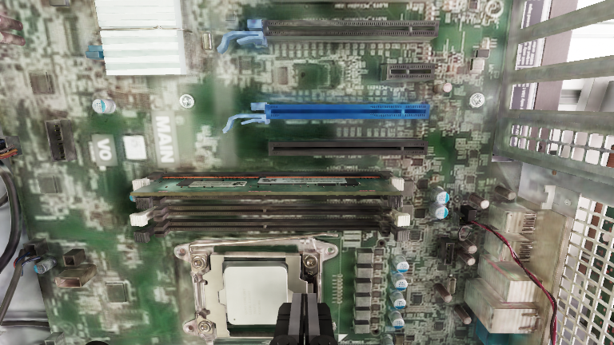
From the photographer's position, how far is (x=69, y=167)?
0.174 metres

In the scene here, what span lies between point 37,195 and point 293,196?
0.155 m

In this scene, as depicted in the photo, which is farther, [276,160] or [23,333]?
[23,333]

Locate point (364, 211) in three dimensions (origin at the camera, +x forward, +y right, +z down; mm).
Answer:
(178, 35, 23)

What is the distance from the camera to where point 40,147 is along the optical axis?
0.172 m

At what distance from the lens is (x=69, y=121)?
167 millimetres

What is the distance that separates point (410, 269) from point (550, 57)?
5.82 inches

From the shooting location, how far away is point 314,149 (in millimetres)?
165

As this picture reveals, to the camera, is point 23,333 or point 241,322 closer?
point 241,322

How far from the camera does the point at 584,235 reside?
0.139 metres

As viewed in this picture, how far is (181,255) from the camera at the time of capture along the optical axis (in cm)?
18.6

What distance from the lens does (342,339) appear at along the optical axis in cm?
20.3

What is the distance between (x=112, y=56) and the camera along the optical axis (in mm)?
152

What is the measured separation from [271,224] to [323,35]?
109 mm

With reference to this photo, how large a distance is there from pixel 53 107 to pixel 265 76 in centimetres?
12.1

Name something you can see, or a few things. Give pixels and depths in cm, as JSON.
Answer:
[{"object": "ram stick", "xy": [227, 183], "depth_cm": 15.6}]

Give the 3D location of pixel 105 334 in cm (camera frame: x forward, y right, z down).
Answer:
(20.1, -13.8, 11.1)

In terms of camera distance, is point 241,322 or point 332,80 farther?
point 241,322
